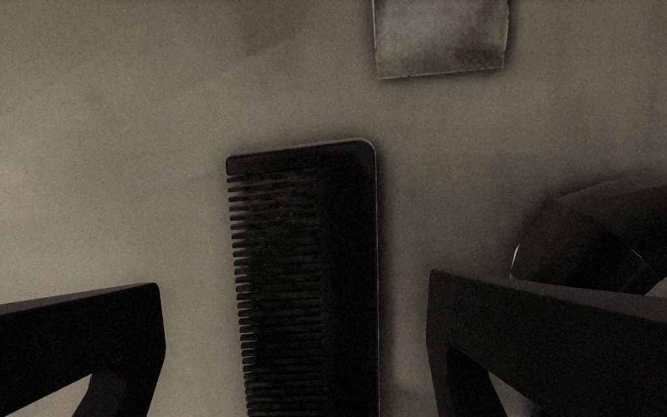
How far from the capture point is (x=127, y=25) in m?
0.09

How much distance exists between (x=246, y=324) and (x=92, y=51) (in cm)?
6.4

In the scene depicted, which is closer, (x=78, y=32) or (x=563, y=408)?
(x=563, y=408)

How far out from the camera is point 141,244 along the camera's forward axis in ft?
0.34

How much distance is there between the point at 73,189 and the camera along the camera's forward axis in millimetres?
100

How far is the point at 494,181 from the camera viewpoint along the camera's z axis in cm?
9.8

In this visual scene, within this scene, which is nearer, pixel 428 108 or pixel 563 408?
pixel 563 408

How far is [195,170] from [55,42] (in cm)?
3.5

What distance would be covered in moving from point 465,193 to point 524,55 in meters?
0.03

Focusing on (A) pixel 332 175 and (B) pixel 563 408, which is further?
(A) pixel 332 175

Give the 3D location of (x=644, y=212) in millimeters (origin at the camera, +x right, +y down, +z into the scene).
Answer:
(50, 1, 77)

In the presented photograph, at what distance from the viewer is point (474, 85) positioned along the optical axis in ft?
0.30

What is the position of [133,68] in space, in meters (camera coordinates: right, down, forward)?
(-0.038, -0.027, 0.093)

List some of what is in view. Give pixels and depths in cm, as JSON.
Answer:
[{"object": "black long comb", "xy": [304, 270], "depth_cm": 10.0}]

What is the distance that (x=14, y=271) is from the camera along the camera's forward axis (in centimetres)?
10.5

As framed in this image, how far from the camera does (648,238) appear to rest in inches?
2.89

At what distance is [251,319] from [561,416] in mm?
76

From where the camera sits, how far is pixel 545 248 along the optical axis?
85 millimetres
